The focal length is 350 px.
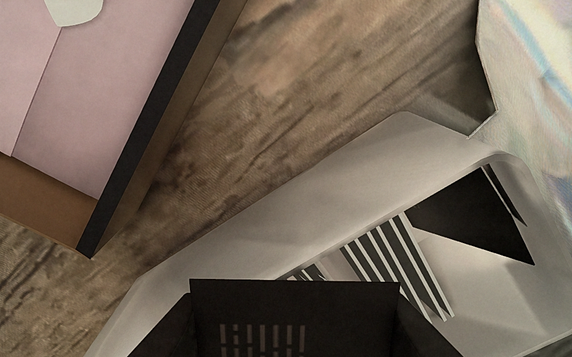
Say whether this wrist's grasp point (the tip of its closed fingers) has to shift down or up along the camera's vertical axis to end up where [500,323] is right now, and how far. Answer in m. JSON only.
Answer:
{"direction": "down", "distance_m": 0.020}

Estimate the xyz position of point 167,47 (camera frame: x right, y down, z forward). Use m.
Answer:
(-0.056, -0.062, 0.163)

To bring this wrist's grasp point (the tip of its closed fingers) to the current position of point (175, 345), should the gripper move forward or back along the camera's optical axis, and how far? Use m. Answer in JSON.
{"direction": "back", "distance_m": 0.023}

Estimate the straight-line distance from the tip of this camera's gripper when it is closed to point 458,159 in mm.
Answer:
69

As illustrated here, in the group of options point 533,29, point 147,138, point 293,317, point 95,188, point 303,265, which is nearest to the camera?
point 293,317

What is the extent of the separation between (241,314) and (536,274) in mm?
125

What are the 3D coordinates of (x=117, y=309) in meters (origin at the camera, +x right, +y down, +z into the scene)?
(-0.092, 0.072, 0.189)

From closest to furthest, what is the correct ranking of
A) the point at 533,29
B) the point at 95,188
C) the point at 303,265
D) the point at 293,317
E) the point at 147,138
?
the point at 293,317 → the point at 303,265 → the point at 147,138 → the point at 533,29 → the point at 95,188

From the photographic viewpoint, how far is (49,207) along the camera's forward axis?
0.168 metres

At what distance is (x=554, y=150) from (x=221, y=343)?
18.1 cm

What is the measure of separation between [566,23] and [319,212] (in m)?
0.148

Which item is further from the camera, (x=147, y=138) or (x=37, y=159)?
(x=37, y=159)

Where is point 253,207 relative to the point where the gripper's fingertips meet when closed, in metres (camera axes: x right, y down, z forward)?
(-0.020, -0.021, 0.094)

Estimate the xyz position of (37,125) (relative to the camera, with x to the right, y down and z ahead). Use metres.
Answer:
(-0.125, -0.027, 0.174)

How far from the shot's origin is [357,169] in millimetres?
150

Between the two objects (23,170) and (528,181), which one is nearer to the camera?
(528,181)

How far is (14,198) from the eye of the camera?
160mm

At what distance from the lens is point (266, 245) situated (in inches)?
5.56

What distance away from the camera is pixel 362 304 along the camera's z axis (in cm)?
9.0

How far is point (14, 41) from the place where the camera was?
16.0cm

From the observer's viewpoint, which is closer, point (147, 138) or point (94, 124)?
point (147, 138)

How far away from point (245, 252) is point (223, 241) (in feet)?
0.107

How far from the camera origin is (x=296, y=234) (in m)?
0.133

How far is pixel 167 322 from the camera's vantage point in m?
0.086

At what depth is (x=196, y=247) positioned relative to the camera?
19.7 cm

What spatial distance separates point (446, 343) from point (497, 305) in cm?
8.4

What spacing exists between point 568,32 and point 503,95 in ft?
0.195
